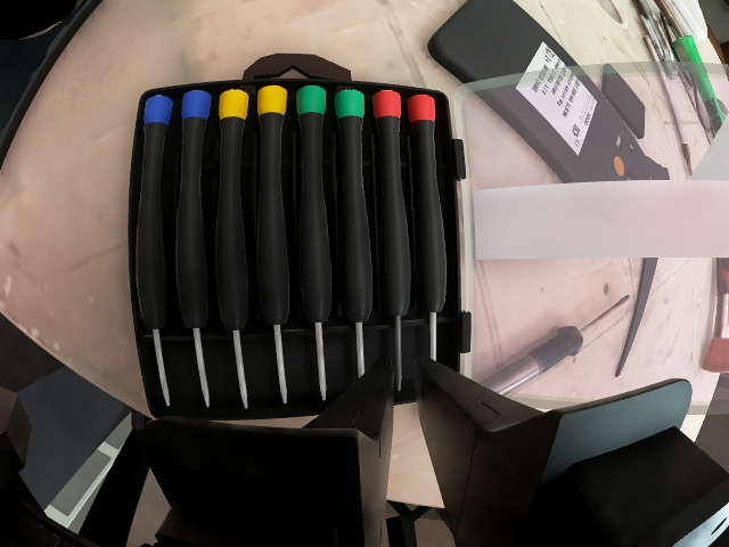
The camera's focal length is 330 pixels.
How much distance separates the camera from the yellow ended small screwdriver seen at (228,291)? 9.8 centimetres
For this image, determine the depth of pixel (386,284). 11.2 centimetres
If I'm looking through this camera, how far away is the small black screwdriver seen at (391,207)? 11.1 centimetres
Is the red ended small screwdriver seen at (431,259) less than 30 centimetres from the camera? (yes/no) yes
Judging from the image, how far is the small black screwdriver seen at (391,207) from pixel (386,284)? 2.6 centimetres
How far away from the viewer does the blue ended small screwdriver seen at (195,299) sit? 9.6 centimetres
